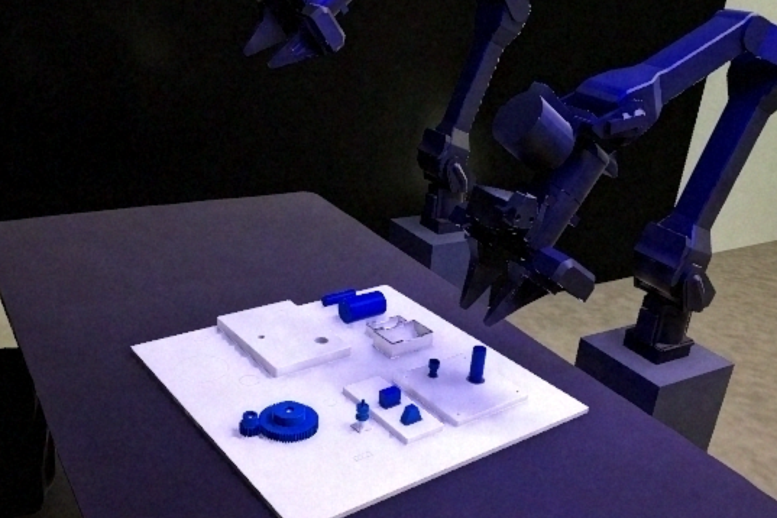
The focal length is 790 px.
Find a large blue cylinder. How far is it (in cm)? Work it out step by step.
Pixel: (368, 310)
Edge pixels: (338, 313), (386, 301)
Size in the image = √((386 − 338)² + (313 − 301)²) = 49 px
Real size ≈ 6.5 cm
Distance = focal length × real size ÷ size in the image = 790 × 6.5 ÷ 49 = 104.8 cm
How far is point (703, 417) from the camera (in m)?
1.040
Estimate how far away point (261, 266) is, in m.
1.194
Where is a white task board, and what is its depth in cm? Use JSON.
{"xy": [387, 453], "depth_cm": 78.4}
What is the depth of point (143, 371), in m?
0.904
